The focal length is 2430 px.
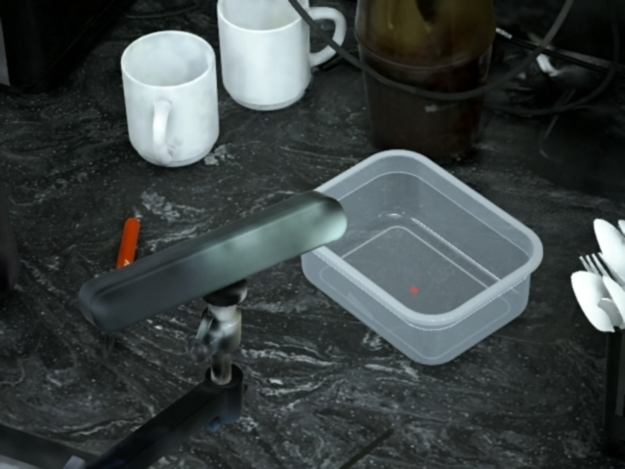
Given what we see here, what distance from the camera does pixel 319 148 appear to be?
2063 mm

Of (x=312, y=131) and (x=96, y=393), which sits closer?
(x=96, y=393)

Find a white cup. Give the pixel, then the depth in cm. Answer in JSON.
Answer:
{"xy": [178, 74], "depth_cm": 206.9}

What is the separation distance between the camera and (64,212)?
2010mm

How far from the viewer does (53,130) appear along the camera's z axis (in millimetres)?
2090

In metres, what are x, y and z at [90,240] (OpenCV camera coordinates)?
(-0.181, 0.005, 1.983)

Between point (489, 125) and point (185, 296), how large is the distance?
2.048ft

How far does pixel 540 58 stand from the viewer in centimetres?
214.8

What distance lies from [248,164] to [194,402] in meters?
0.51

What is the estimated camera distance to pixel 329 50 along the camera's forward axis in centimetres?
210.8

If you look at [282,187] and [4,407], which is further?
[282,187]

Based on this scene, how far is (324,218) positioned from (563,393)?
37.5 centimetres

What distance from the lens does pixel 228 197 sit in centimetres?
201.8

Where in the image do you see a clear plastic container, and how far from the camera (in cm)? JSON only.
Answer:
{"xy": [433, 274], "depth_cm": 194.0}

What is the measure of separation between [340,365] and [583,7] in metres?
0.44

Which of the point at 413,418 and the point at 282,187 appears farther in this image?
the point at 282,187

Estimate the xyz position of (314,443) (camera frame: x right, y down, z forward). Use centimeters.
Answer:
(0.2, 15.5, 180.8)

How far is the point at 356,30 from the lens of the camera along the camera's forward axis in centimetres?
198.8

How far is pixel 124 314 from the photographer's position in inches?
59.19
